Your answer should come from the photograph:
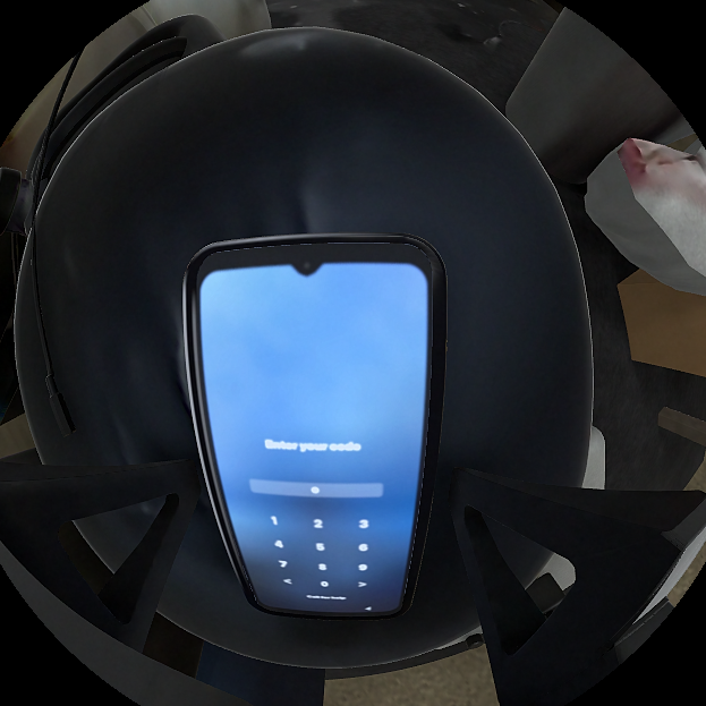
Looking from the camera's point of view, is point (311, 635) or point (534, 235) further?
point (311, 635)

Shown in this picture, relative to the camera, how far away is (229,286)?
0.250 feet

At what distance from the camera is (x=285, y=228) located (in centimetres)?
8.4

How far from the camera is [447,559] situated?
10.1 cm

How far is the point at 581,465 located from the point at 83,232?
0.889 ft

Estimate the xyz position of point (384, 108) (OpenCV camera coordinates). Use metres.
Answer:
(0.012, -0.093, 0.078)

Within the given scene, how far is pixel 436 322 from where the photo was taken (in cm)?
7.7

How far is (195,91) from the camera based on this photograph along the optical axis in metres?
0.07

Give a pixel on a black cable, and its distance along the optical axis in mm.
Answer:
(62, 423), 84 mm

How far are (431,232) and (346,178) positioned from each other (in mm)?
34

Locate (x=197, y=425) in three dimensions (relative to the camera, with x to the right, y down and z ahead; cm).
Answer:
(-5.1, 2.4, 8.1)

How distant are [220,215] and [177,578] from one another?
19.1 centimetres

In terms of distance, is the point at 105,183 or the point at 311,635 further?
the point at 311,635

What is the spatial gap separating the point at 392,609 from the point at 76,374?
19.3 centimetres

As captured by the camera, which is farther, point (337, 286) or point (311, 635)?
point (311, 635)

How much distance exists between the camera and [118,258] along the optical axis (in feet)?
0.28

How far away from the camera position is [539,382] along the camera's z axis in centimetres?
9.0

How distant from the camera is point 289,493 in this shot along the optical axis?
0.278 feet

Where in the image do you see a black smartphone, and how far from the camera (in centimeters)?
(298, 389), 8.0 centimeters
